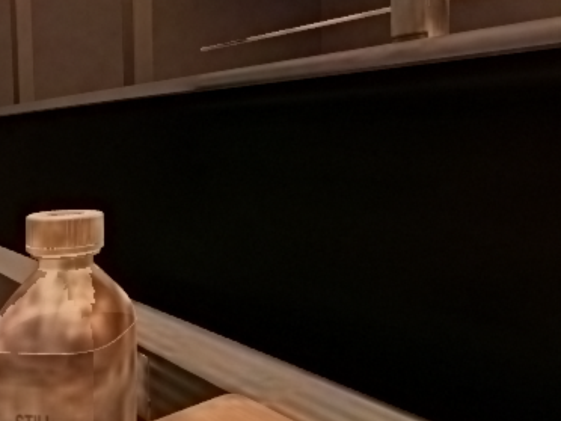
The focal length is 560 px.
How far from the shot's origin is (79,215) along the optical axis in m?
0.257

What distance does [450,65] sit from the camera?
574mm

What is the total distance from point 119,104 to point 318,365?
0.668m

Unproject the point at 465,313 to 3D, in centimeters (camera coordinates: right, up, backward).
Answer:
(19.6, -10.8, -58.7)

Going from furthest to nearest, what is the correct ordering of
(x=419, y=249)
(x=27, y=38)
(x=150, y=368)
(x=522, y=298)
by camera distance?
(x=27, y=38)
(x=150, y=368)
(x=419, y=249)
(x=522, y=298)

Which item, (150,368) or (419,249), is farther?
(150,368)

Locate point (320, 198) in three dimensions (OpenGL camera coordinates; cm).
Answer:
(5.4, 1.6, -73.1)

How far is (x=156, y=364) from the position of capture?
0.756 m

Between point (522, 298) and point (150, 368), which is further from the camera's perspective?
point (150, 368)

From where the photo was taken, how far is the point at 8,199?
1680 mm

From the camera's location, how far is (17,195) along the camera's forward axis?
161.8 cm

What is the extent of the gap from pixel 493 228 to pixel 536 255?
48 mm

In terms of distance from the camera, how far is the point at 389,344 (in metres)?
0.666

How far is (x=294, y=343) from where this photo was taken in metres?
0.792

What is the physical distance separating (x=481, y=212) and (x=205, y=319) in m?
0.542

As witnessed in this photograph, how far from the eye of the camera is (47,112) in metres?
1.407

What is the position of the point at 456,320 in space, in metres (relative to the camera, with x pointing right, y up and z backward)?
(0.189, -0.117, -0.596)

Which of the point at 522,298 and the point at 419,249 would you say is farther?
the point at 419,249

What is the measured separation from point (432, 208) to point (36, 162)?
3.922ft

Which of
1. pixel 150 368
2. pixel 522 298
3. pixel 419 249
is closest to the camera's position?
pixel 522 298

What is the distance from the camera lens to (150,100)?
1.034 metres

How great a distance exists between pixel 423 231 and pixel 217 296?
16.39 inches

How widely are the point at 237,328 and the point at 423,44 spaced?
0.525 meters
